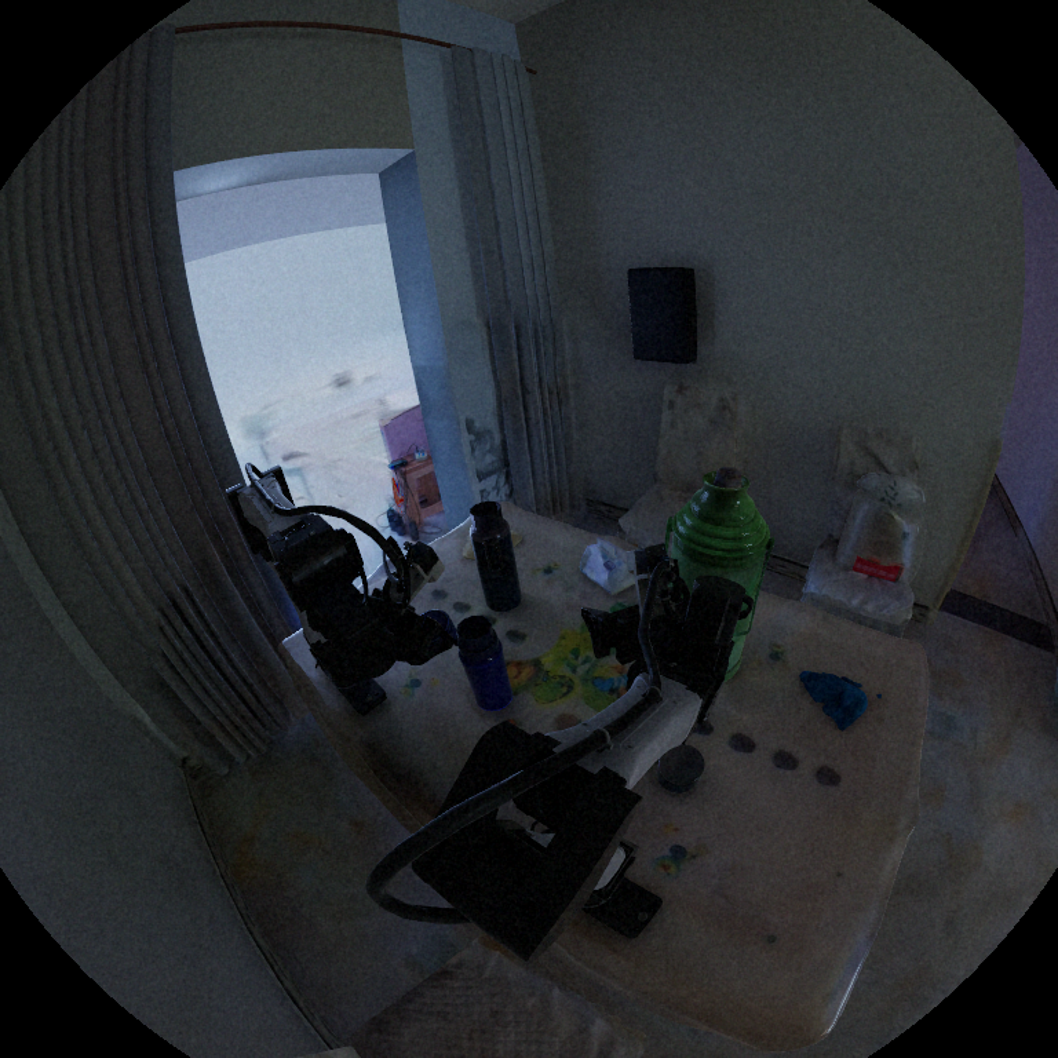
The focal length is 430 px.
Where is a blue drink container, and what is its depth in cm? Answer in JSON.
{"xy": [478, 666], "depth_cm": 66.2}
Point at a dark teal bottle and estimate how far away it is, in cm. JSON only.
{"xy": [484, 529], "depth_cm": 85.7}
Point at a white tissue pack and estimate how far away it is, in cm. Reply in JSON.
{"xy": [604, 565], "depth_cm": 95.9}
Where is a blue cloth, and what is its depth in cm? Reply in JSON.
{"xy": [847, 699], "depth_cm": 58.0}
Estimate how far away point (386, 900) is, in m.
0.154
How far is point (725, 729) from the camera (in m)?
0.624
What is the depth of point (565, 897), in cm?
15.5
